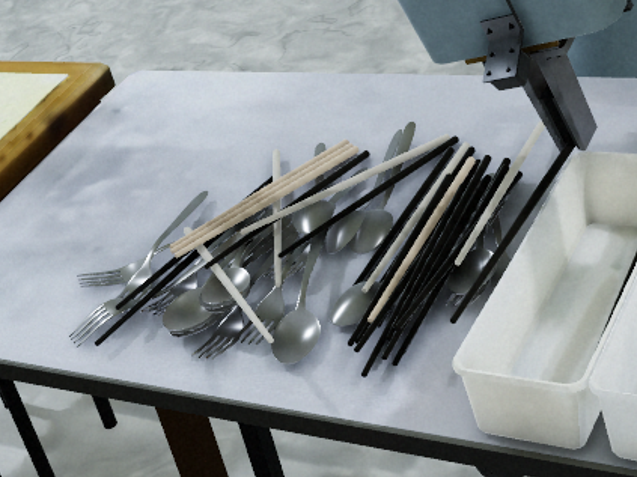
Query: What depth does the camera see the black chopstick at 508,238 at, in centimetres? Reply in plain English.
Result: The distance between the camera and the black chopstick at 508,238 comes out to 94.3cm.
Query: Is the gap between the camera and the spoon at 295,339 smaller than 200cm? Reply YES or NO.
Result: YES.
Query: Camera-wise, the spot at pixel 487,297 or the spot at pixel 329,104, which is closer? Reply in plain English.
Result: Of the spot at pixel 487,297 and the spot at pixel 329,104, the one in front from the camera's view is the spot at pixel 487,297.
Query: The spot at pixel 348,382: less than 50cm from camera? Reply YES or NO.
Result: NO.
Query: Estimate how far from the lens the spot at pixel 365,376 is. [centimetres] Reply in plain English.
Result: The spot at pixel 365,376 sits 97.1cm from the camera.
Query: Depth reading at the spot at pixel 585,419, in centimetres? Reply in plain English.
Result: The range from the camera to the spot at pixel 585,419 is 87.0cm.
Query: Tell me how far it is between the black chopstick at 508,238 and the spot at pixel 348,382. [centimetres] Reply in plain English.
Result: From the black chopstick at 508,238 to the spot at pixel 348,382 it is 16.1cm.
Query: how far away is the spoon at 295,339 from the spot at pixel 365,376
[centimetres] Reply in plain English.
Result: The actual distance between the spot at pixel 365,376 and the spoon at 295,339 is close to 8.8cm.
